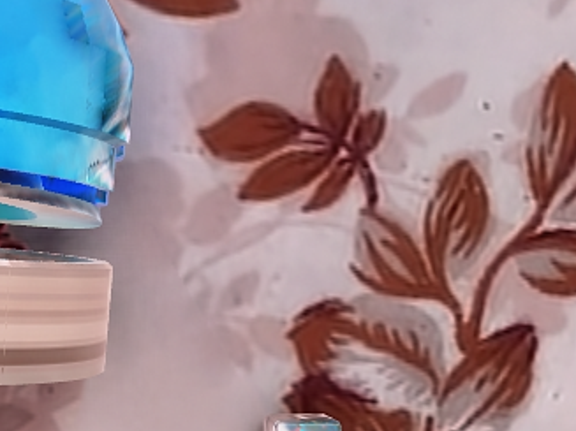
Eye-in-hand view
What depth does the camera see the small rectangular block seen at <288, 430> at (meters)? Leave out the unit. 0.191
Distance of the surface at <59, 88> from the lens (meters)? Leave out the unit. 0.161
depth of the surface at <53, 76>
In meters, please. Leave out the unit. 0.161
Please estimate how far the small rectangular block seen at <288, 430> lies from the surface at <44, 319>. In meters, please. Leave out the unit. 0.049
Are the camera and the surface at <272, 428> separated by more than 0.1 m? yes
Find the depth of the surface at <80, 259>. In meters, please. Leave out the unit. 0.189
